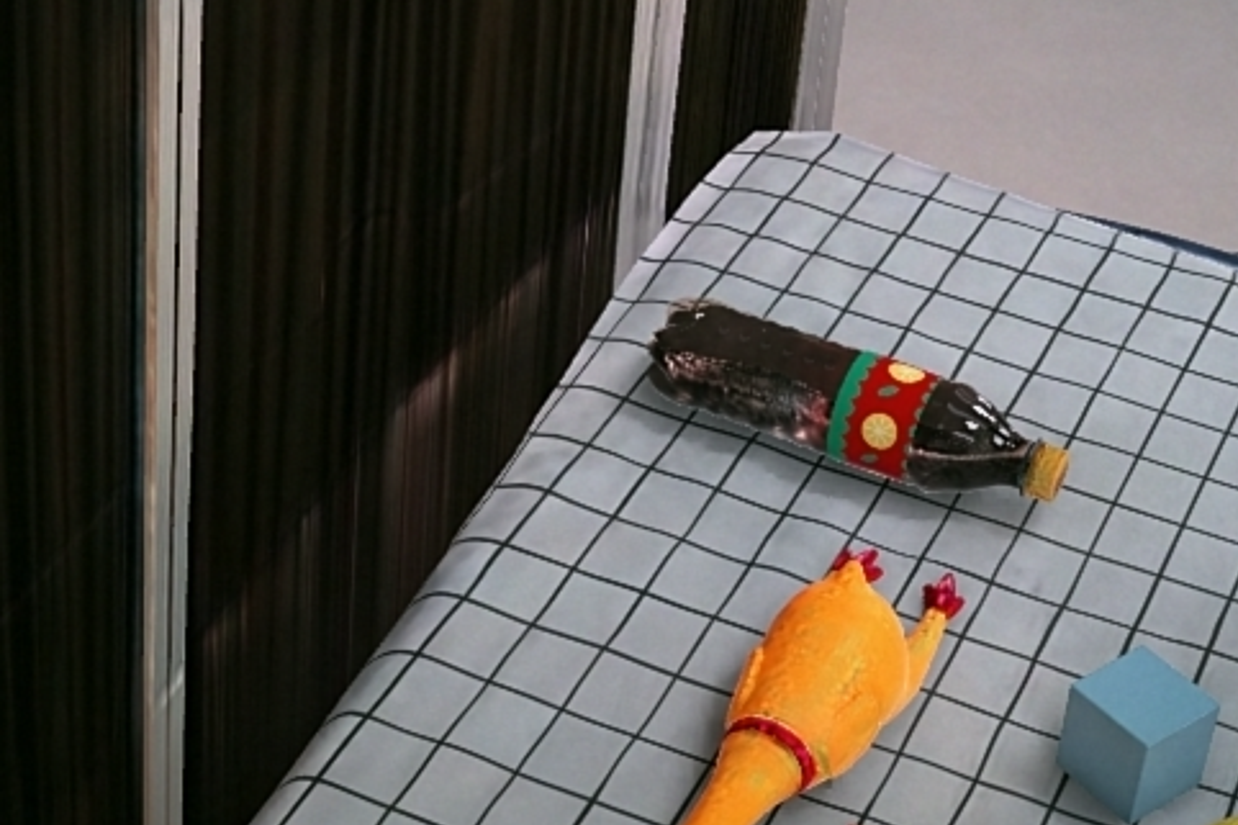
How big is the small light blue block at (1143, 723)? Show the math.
True size ≈ 6.9 cm
Endpoints: (1087, 791), (1183, 676)
Apparent size = √((1183 - 1087)² + (791 - 676)²) = 150 px
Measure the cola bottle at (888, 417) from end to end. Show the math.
True size ≈ 21.2 cm
Endpoints: (652, 334), (1029, 467)
Apparent size = √((1029 - 652)² + (467 - 334)²) = 400 px
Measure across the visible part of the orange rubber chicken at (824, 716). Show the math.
True size ≈ 6.7 cm
Endpoints: (747, 663), (868, 746)
Apparent size = √((868 - 747)² + (746 - 663)²) = 147 px
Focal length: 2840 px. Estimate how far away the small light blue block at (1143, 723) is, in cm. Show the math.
Distance from the camera = focal length × true size / apparent size = 2840 × 6.9 / 150 = 130.6 cm
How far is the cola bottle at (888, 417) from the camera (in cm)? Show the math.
Distance from the camera = focal length × true size / apparent size = 2840 × 21.2 / 400 = 150.5 cm
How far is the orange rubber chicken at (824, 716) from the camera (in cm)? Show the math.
Distance from the camera = focal length × true size / apparent size = 2840 × 6.7 / 147 = 129.4 cm
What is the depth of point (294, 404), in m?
1.729
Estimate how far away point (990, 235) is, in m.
1.713
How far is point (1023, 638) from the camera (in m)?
1.409
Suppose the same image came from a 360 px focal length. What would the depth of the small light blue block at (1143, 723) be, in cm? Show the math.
Distance from the camera = focal length × true size / apparent size = 360 × 6.9 / 150 = 16.6 cm
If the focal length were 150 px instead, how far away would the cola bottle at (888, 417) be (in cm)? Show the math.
Distance from the camera = focal length × true size / apparent size = 150 × 21.2 / 400 = 8.0 cm
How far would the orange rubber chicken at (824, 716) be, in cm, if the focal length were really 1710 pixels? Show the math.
Distance from the camera = focal length × true size / apparent size = 1710 × 6.7 / 147 = 77.9 cm
